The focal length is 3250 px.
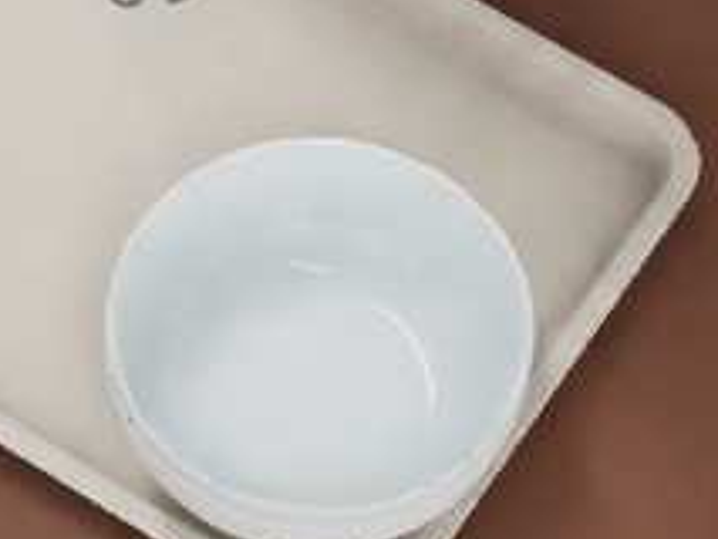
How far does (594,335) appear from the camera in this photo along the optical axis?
99.0 cm

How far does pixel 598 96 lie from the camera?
101.3cm

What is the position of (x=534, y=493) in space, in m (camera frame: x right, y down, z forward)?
(0.052, 0.066, 0.962)

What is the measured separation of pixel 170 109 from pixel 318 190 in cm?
7.9

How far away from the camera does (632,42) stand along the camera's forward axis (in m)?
1.044

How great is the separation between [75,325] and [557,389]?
0.478 ft

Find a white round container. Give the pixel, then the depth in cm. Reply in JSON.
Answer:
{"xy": [291, 405], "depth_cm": 94.9}

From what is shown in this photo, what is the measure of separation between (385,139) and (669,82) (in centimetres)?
9.6

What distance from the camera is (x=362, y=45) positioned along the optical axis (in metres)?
1.032

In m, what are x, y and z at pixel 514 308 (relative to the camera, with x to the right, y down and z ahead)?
(0.044, 0.011, 0.932)

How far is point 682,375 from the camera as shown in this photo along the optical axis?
3.230 ft

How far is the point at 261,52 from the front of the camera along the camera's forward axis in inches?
40.49

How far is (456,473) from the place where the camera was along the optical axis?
2.928 ft

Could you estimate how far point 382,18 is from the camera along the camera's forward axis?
1.037 meters
